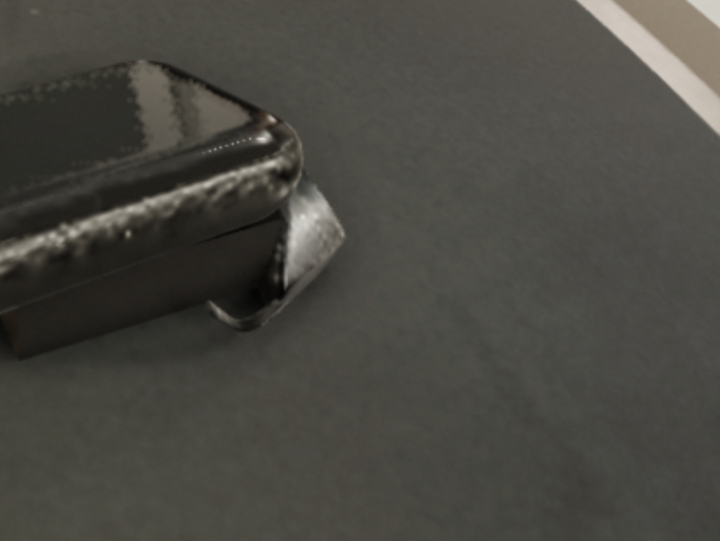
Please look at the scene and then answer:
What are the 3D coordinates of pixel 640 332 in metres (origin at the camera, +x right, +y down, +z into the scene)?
(0.039, 0.008, 0.119)

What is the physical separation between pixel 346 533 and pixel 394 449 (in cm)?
1.2

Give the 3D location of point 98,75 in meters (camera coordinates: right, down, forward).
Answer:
(-0.031, -0.024, 0.103)

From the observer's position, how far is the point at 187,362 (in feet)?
0.313

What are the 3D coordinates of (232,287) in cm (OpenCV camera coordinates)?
(-1.5, 0.2, 10.2)

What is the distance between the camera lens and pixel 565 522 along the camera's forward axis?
0.096 meters

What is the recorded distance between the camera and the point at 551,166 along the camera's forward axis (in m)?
0.137

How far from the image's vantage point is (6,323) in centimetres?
9.0

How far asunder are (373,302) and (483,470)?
25 millimetres

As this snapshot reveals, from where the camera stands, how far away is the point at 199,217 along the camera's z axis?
85mm

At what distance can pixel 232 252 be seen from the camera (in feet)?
0.316

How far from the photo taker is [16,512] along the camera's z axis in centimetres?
7.8

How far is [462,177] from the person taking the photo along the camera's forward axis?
129 mm

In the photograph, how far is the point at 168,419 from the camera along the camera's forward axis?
9.0 centimetres
